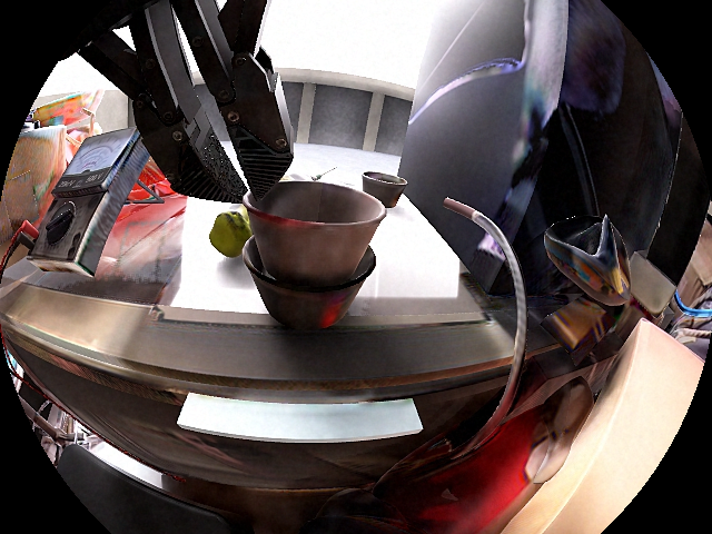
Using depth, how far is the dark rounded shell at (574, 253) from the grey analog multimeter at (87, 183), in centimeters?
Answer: The grey analog multimeter at (87, 183) lies at a distance from the dark rounded shell at (574, 253) of about 43 cm.
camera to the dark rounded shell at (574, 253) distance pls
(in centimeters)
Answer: The range from the camera to the dark rounded shell at (574, 253) is 14 cm.
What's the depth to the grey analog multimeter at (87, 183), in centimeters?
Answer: The camera depth at the grey analog multimeter at (87, 183) is 13 cm.
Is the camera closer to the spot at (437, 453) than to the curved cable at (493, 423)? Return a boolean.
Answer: false
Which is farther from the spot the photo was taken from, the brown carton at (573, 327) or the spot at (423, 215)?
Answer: Seen from the camera, of the brown carton at (573, 327) and the spot at (423, 215) the further one is the spot at (423, 215).
